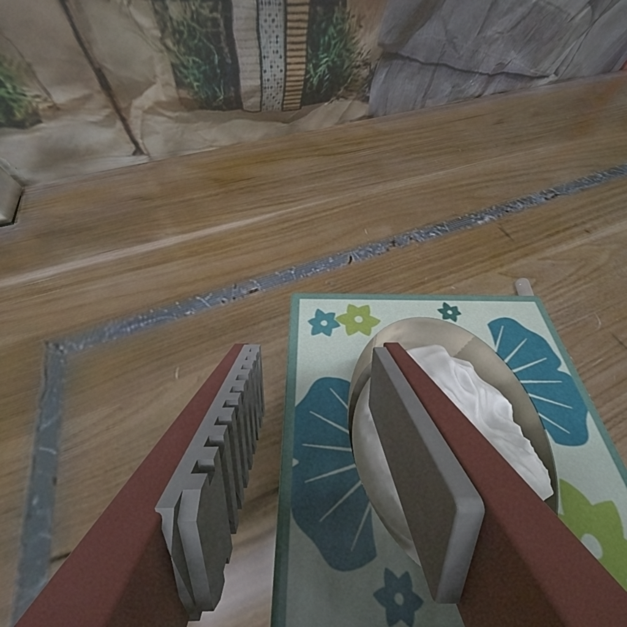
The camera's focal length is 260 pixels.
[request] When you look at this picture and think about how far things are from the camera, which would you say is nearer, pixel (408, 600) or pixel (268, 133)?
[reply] pixel (408, 600)
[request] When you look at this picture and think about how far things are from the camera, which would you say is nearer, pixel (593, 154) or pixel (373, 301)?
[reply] pixel (373, 301)
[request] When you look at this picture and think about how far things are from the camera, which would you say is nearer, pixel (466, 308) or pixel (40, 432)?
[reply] pixel (466, 308)
